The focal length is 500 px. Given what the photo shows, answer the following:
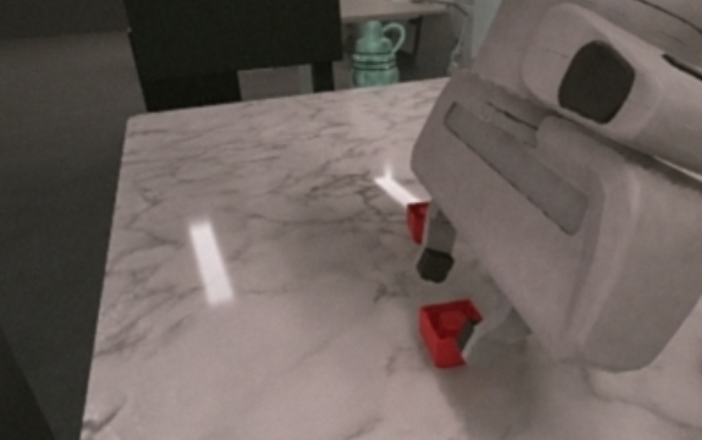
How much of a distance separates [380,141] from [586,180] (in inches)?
18.47

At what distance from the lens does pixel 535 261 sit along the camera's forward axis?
0.190 metres

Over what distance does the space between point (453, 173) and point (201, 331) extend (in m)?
0.186

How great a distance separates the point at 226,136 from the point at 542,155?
0.545m

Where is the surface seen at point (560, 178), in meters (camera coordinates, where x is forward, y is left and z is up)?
(0.192, -0.083, 0.016)

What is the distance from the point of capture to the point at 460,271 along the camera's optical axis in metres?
0.362

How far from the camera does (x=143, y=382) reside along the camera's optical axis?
284 millimetres

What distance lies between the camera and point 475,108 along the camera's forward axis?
0.866 feet

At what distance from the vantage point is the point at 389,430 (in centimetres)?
24.4

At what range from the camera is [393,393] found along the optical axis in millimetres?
265

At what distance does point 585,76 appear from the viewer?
0.168 metres

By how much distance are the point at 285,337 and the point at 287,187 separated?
0.233m

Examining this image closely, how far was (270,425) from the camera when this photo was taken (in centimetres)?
25.2

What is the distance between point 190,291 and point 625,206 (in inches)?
11.63

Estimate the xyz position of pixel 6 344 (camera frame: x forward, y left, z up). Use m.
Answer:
(0.392, 0.262, -0.095)

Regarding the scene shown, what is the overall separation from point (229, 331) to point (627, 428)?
23.0 cm

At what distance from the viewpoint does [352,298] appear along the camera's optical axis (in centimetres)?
34.2

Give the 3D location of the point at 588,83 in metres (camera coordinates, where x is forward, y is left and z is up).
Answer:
(0.166, -0.082, 0.047)
